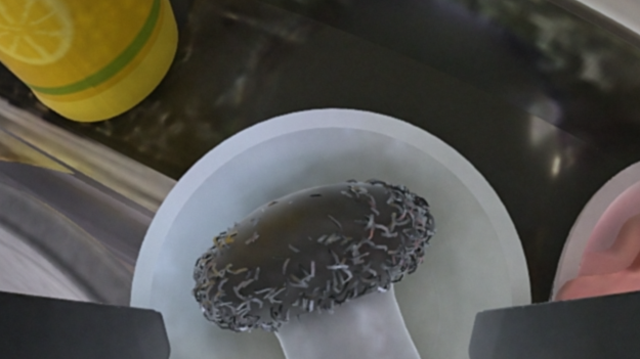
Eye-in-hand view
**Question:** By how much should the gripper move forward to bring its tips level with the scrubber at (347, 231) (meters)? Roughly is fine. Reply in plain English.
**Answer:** The fingertips would come level with the scrubber at (347, 231) after a forward move of 0.01 meters.

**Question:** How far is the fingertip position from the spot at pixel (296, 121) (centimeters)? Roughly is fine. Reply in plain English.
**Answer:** The separation between the fingertips and the spot at pixel (296, 121) measures 5 centimeters.

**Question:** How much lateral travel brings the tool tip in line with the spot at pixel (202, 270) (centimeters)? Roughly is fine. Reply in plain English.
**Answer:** For the fingers to line up with the spot at pixel (202, 270), the hand should shift 3 centimeters left.

